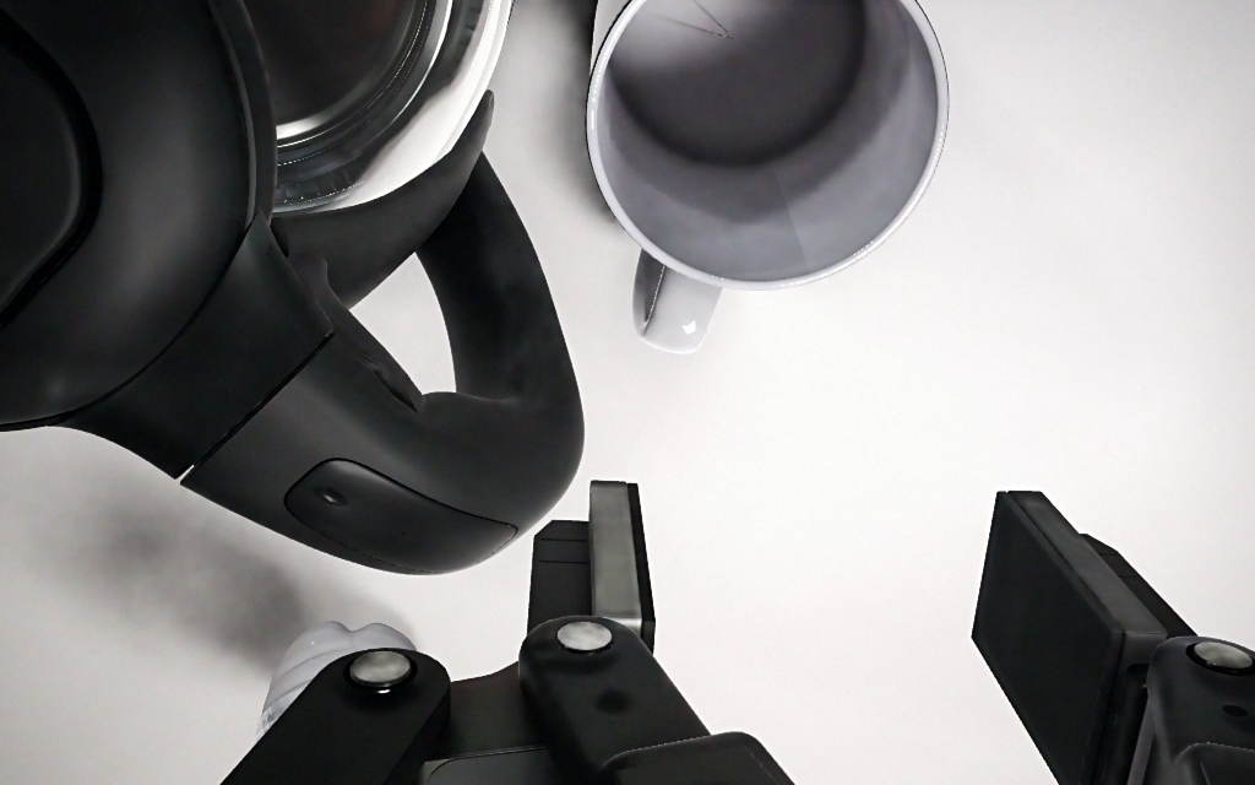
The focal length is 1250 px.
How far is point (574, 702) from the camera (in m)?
0.108
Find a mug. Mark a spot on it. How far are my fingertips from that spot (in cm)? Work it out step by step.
Where the fingertips would meet: at (809, 552), depth ≈ 16.8 cm
Mug: at (813, 180), depth ≈ 37.0 cm
Ahead = object depth − fingertip depth = 37.0 − 16.8 = 20.2 cm
Right of the fingertips ≈ 3.1 cm
Down from the fingertips ≈ -8.4 cm
Straight-line distance = √(ahead² + right² + down²) = √(20.2² + 3.1² + (-8.4)²) = 22.1 cm
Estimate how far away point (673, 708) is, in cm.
10.7
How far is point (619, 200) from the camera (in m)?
0.314
